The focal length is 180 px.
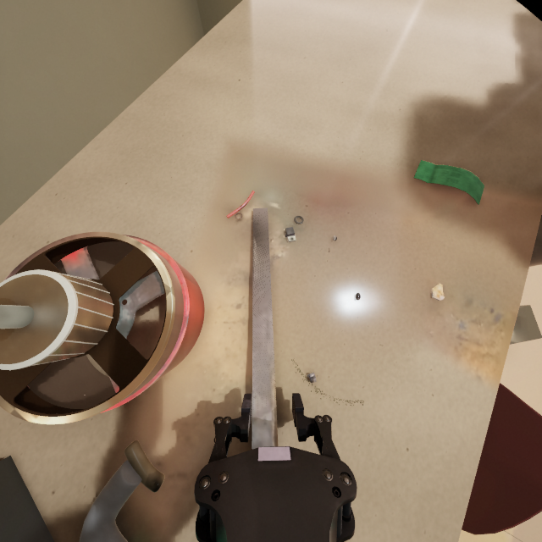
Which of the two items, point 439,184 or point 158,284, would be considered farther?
point 439,184

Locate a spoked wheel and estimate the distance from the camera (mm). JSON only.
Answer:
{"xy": [64, 323], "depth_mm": 105}

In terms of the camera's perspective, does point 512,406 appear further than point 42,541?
Yes

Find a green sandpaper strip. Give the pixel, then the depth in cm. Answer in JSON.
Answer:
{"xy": [459, 176], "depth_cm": 26.0}

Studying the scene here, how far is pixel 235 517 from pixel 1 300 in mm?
175

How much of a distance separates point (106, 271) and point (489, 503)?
3.020ft

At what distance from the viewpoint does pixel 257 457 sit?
0.379ft

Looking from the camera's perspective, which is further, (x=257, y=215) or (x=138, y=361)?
(x=257, y=215)

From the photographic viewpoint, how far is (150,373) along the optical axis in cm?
13.3

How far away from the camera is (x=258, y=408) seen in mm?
180

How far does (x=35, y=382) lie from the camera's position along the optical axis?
152 millimetres

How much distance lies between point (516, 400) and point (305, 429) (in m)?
0.75

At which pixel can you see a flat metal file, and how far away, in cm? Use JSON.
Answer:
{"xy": [267, 406], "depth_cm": 18.1}

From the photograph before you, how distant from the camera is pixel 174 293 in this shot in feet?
0.48

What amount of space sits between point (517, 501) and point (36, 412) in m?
0.92

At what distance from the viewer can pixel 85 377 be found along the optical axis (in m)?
0.18

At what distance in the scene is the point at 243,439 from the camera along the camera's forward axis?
0.467 ft

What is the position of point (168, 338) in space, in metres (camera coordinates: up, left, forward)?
(-0.050, 0.076, 0.137)

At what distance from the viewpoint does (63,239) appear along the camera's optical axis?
151 mm

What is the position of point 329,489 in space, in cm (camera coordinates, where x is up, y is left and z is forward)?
(-11.9, -3.1, 10.0)
